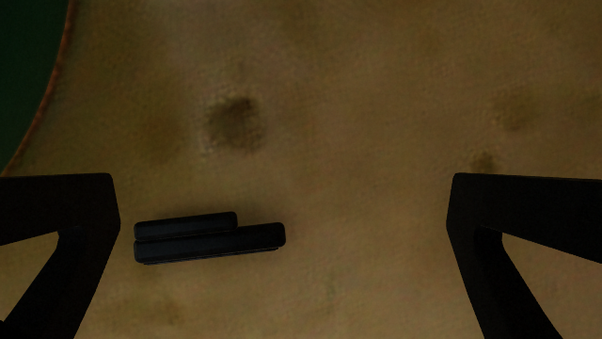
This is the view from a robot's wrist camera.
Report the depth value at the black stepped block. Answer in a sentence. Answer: The depth of the black stepped block is 126 millimeters.
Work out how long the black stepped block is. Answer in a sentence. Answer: The estimated length of the black stepped block is 47 millimeters.
